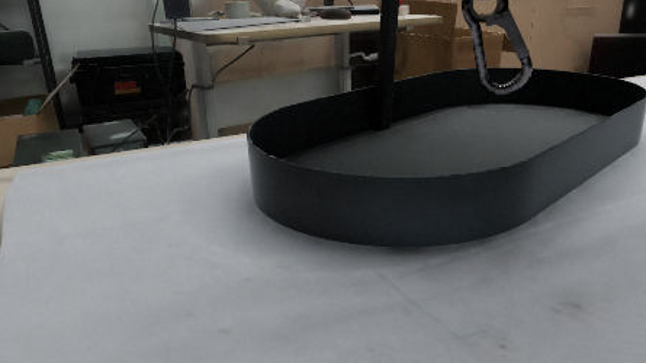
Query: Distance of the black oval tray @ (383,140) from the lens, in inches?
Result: Close to 13.7 in.
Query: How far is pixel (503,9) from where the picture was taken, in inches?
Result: Pixel (503,9) sits about 8.5 in away.
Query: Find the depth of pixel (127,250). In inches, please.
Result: Depth: 8.7 in.
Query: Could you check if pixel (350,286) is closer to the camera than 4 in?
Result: No.
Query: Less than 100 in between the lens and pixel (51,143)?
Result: Yes.
